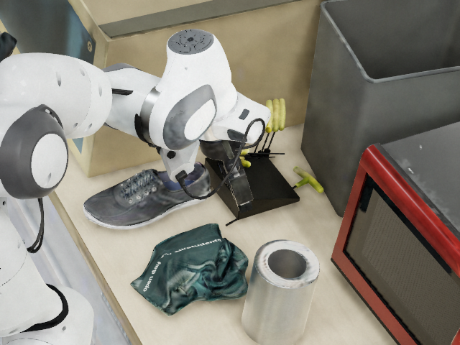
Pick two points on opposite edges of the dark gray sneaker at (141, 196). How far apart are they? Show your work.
True span ≈ 8.8 cm
Edges: (133, 176), (152, 222)
Span in the image = √((152 − 133)² + (222 − 176)²) = 50 px
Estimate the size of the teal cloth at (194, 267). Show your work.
True span ≈ 20.3 cm
Edges: (130, 284), (246, 255)
Span in the image = √((246 − 130)² + (284 − 255)²) = 120 px
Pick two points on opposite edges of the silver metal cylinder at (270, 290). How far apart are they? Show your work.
True span ≈ 10.5 cm
Edges: (248, 285), (311, 301)
Span in the image = √((311 − 248)² + (301 − 285)²) = 65 px
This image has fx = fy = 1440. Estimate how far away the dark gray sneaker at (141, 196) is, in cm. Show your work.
Depth = focal length × true span ÷ span in the image = 1440 × 8.8 ÷ 50 = 253.4 cm
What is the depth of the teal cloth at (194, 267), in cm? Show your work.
Depth = focal length × true span ÷ span in the image = 1440 × 20.3 ÷ 120 = 243.6 cm
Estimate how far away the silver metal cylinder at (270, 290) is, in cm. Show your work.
Depth = focal length × true span ÷ span in the image = 1440 × 10.5 ÷ 65 = 232.6 cm
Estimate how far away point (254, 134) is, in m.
2.18
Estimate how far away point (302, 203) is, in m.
2.61
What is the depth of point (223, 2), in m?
2.47
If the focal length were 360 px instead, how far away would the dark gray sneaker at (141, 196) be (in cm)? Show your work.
Depth = focal length × true span ÷ span in the image = 360 × 8.8 ÷ 50 = 63.4 cm
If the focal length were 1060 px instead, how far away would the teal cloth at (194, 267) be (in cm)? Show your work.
Depth = focal length × true span ÷ span in the image = 1060 × 20.3 ÷ 120 = 179.3 cm
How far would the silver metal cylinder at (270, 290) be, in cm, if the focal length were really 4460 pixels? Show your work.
Depth = focal length × true span ÷ span in the image = 4460 × 10.5 ÷ 65 = 720.5 cm
